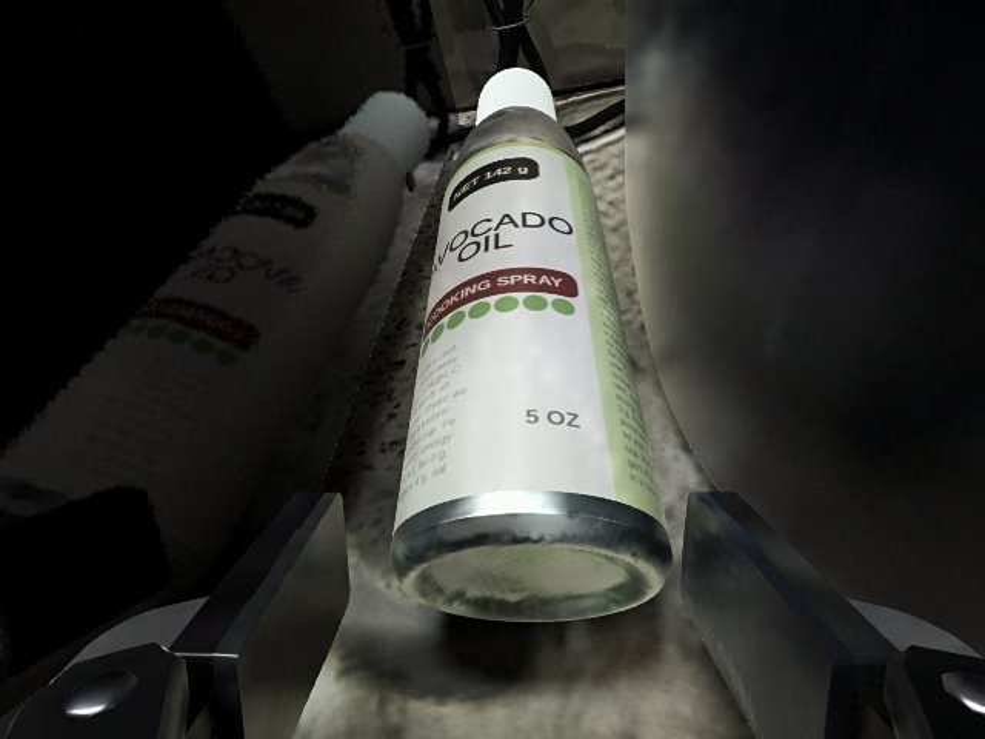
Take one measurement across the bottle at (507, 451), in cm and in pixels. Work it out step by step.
Actual size ≈ 12.4 cm
Endpoints: (449, 176), (544, 621)
Size in the image = √((544 - 449)² + (621 - 176)²) = 455 px
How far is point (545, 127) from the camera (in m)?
0.160
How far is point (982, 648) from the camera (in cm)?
7.6
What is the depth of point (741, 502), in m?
0.079
